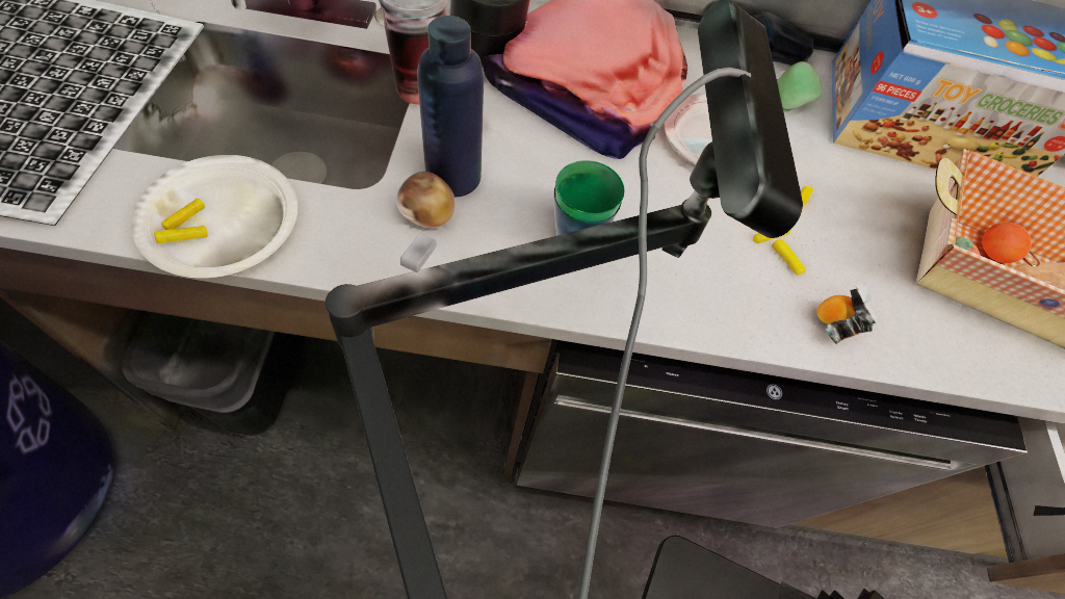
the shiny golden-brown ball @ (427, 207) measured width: 7.0 centimeters
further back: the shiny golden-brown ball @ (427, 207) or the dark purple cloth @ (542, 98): The dark purple cloth
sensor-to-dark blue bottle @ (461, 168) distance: 73.7 centimeters
